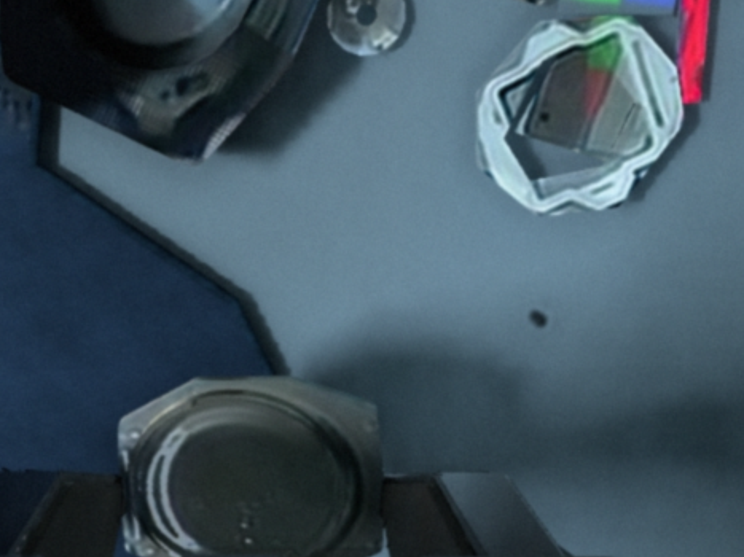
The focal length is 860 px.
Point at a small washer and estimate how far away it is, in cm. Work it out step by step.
Pixel: (389, 26)
Edge pixels: (326, 14), (404, 14)
Apparent span = 404 - 326 = 78 px
Physical span ≈ 1.1 cm
Distance = focal length · physical span / apparent span = 860 · 1.1 / 78 = 12.1 cm
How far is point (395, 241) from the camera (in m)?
0.133
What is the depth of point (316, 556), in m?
0.120
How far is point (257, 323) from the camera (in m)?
0.137
